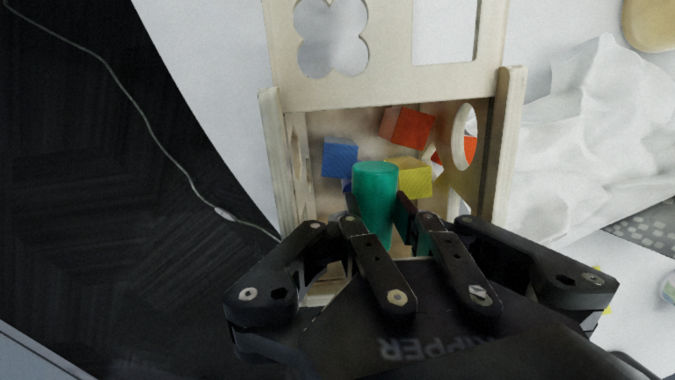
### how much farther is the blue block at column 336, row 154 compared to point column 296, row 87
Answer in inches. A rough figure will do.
3

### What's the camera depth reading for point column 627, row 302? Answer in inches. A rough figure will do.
14

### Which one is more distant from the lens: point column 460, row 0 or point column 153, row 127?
point column 153, row 127

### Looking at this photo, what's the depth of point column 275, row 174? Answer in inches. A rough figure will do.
5

